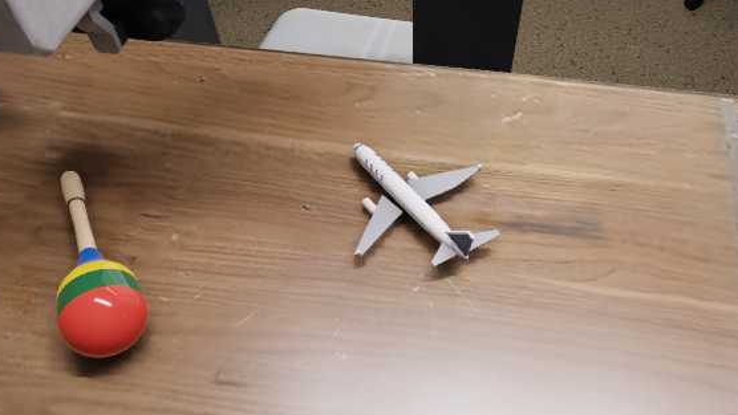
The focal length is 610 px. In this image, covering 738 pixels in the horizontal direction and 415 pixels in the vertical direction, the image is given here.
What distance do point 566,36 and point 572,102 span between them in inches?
58.62

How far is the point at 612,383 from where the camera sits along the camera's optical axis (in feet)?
1.321

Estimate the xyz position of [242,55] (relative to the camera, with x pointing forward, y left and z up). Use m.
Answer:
(0.620, 0.129, 0.156)

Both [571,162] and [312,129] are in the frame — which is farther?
[312,129]

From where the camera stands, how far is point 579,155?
0.518 m

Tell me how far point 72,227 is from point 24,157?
10.3cm

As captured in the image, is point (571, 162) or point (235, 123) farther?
point (235, 123)

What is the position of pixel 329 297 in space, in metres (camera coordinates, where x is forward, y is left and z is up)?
(0.452, 0.029, -0.067)

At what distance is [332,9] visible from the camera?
6.723 feet

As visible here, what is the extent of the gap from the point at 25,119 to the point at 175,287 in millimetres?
256

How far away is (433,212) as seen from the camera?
1.515 feet

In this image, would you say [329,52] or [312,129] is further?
[329,52]

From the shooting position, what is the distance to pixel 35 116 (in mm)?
584

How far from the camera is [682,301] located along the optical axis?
0.434 m

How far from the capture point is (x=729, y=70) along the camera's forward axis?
5.821 feet

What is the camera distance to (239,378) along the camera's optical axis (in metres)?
0.421

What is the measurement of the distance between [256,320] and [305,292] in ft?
0.133
